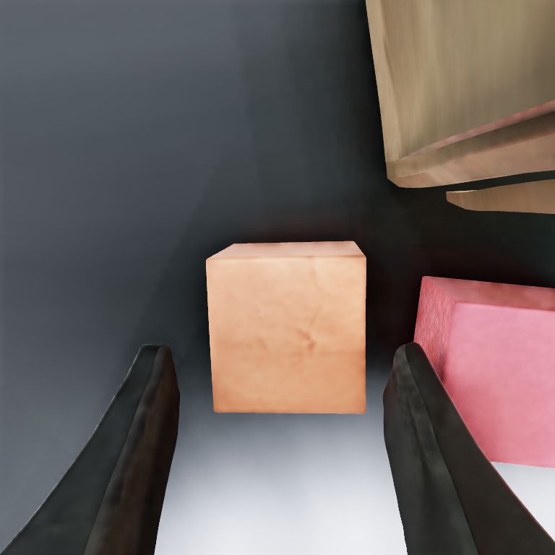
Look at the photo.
The spot at pixel 450,45 — depth? Roughly is fine.
around 2 inches
How far into the scene is the spot at pixel 68,52, counting from the camera? Roughly is fine.
around 5 inches
How far off is the orange cube block @ 281,316 from whoever took this picture? Roughly is fine.
around 4 inches
Is the spot at pixel 136,436 farther from the camera than the spot at pixel 211,450, or is it the other way around?
the spot at pixel 211,450
